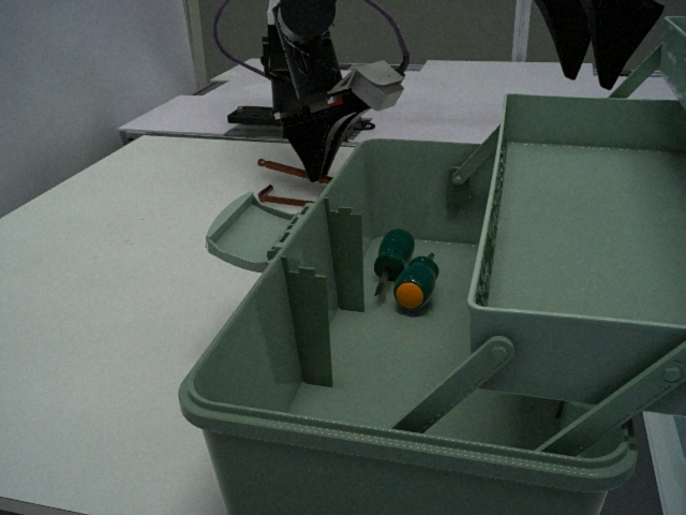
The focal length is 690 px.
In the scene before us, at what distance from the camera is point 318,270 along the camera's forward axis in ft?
1.781

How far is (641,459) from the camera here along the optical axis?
44.1 centimetres

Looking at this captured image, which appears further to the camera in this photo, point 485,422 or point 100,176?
point 100,176

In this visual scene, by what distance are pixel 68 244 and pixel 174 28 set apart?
679 mm

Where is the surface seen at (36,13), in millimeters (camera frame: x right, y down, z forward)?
(-415, -330, 939)

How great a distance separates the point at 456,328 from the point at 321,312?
0.144 m

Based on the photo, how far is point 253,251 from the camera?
510mm

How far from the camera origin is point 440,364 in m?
0.526

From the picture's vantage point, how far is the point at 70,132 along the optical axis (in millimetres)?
1020

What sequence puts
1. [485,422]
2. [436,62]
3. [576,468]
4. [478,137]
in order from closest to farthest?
[576,468] < [485,422] < [478,137] < [436,62]

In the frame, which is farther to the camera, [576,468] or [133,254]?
[133,254]

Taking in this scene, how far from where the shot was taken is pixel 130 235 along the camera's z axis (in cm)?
76.2

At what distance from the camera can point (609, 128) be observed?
0.606 meters

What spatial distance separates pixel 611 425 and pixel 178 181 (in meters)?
0.715

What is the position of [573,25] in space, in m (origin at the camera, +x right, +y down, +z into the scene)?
(0.220, -0.221, 0.662)

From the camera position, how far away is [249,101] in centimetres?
126.1

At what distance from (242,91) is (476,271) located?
1088 millimetres
